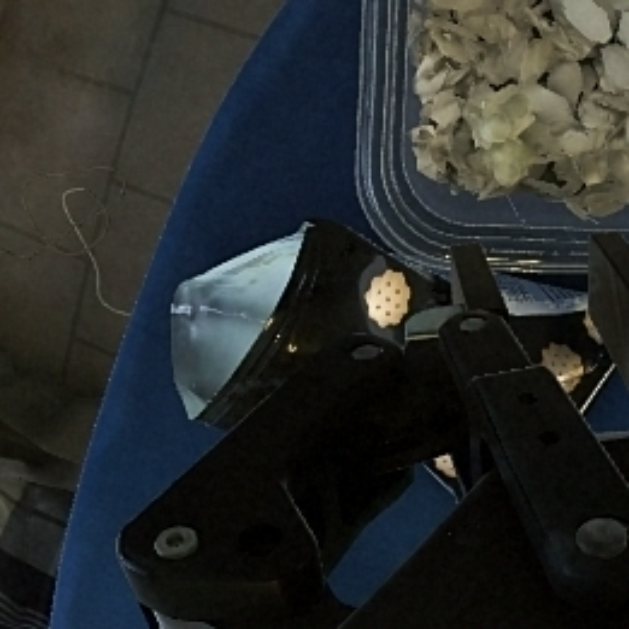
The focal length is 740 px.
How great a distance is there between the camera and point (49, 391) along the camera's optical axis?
1343 mm

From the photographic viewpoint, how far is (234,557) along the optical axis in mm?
80

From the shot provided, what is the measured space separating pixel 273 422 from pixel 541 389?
0.037 m

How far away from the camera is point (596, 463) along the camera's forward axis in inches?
3.13

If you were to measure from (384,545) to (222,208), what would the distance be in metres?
0.174

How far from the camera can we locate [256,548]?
85 millimetres

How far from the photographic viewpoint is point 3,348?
139.2 cm

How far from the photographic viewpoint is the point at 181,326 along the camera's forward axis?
0.909 ft

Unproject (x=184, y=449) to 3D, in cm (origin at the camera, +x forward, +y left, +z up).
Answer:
(33.9, 6.1, -6.3)

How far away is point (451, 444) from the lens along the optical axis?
124mm

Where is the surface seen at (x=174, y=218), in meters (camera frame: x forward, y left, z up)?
(0.309, 0.059, 0.039)

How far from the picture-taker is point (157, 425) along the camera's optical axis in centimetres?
33.7

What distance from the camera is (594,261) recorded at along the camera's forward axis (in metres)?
0.156

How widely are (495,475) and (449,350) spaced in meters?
0.029

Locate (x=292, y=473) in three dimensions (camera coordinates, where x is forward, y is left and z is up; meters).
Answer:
(0.097, 0.003, -0.021)
